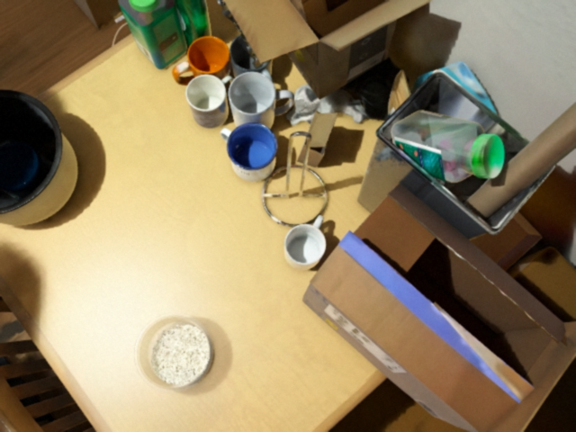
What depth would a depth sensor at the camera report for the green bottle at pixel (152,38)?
1081 mm

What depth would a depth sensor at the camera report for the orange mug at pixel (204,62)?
1190 mm

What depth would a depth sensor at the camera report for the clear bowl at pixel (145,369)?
991 mm

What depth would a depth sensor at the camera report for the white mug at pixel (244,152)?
1154 mm

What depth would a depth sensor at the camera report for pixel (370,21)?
836 mm

